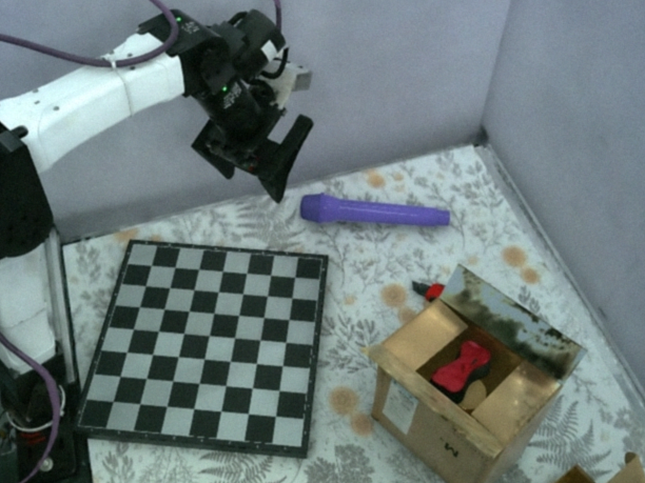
**Taking the large brown cardboard box at (536, 373) as the reference, how far behind it is the purple cylinder at (345, 209) in depth in meters? Reply in plain English.**
About 0.351m.

**Is the distance from the camera to the spot at (358, 213) smaller than the distance from the camera to the spot at (116, 477)?**
No

**depth check: the spot at (223, 63) vs the spot at (56, 289), which is farther
Reply in plain English.**
The spot at (56, 289) is deeper.

**What's the 3D distance the purple cylinder at (345, 209) to the spot at (116, 477) in meters? Reply in plain English.**
The distance is about 0.500m.

**Would you say the spot at (158, 279) sits under 2m away from the camera?**
Yes

